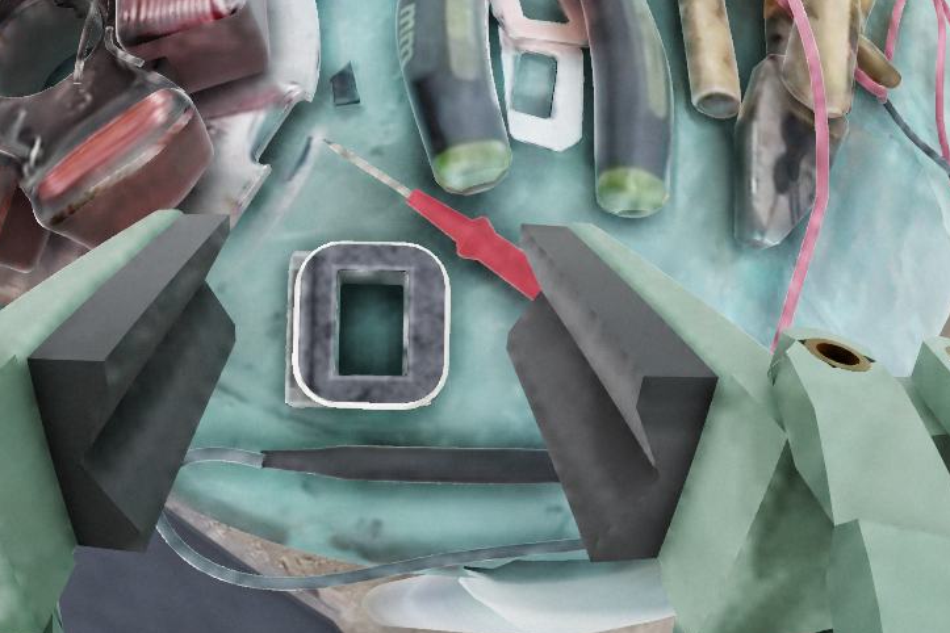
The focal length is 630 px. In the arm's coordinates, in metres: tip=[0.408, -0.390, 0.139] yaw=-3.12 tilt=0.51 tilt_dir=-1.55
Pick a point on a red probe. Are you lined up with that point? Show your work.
Red probe: at (482, 246)
Where the gripper would land: (371, 310)
Offset right in the picture: about 0.023 m
Offset up in the picture: about 0.014 m
Picture right, in the arm's axes = (cos(yaw), sin(yaw)) = (cos(-3.12), sin(-3.12)) = (-1.000, -0.022)
Picture up, in the arm's axes = (-sin(yaw), cos(yaw)) = (0.022, -1.000)
Move = offset right * picture right + offset up * picture up = 0.023 * (-1.000, -0.022) + 0.014 * (0.022, -1.000) = (-0.023, -0.015) m
Target = tip + move = (0.408, -0.390) + (-0.023, -0.015) = (0.385, -0.405) m
Distance to move = sqrt((-0.023)^2 + (-0.015)^2) = 0.027 m
Lined up (within 0.02 m)? 0.027 >= 0.02, so no
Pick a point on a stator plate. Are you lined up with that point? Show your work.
Stator plate: at (185, 43)
Where the gripper would land: (371, 310)
Offset right in the picture: about -0.037 m
Offset up in the picture: about 0.047 m
Picture right, in the arm's axes = (cos(yaw), sin(yaw)) = (cos(-3.12), sin(-3.12)) = (-1.000, -0.022)
Picture up, in the arm's axes = (-sin(yaw), cos(yaw)) = (0.022, -1.000)
Move = offset right * picture right + offset up * picture up = -0.037 * (-1.000, -0.022) + 0.047 * (0.022, -1.000) = (0.038, -0.046) m
Target = tip + move = (0.408, -0.390) + (0.038, -0.046) = (0.446, -0.436) m
Distance to move = sqrt(0.038^2 + (-0.046)^2) = 0.060 m
Lined up (within 0.02 m)? 0.060 >= 0.02, so no
